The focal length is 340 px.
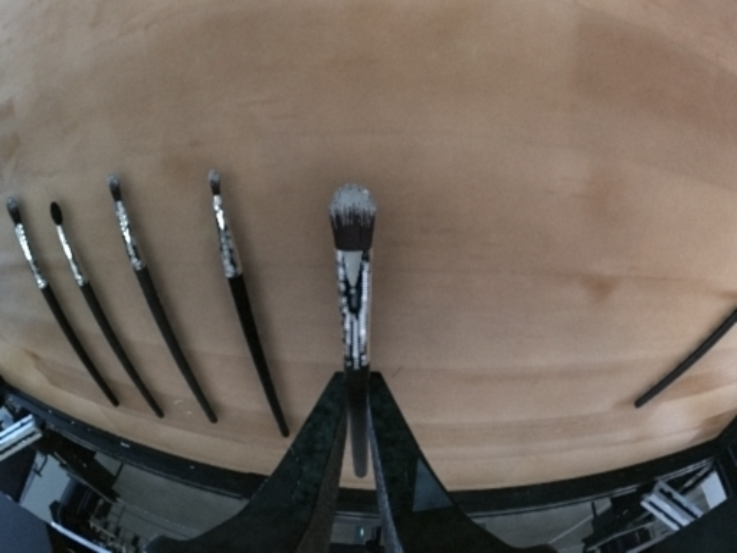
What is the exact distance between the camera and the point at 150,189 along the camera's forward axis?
0.328 feet

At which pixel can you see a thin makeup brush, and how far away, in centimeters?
[88, 288], 12.4 centimeters

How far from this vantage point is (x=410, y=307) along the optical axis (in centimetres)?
11.9

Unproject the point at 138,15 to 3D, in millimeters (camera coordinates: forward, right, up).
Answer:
(66, -71, 81)

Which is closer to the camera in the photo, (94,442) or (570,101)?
(570,101)

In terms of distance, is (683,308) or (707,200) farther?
(683,308)

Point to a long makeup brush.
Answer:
(43, 285)

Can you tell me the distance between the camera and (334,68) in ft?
0.255

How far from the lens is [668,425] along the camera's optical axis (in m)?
0.165

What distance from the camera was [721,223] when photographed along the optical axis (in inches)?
3.34

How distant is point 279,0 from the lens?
67 mm

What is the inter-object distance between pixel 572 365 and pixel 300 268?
0.123 m

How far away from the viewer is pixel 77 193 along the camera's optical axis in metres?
0.102

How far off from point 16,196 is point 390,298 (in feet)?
0.635

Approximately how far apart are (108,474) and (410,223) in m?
0.723

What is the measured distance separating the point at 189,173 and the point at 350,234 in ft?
0.209

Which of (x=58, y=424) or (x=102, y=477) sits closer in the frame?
(x=58, y=424)

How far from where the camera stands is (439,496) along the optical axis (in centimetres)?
6.4

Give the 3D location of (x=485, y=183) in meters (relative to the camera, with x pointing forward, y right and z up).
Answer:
(0.092, 0.034, 0.027)
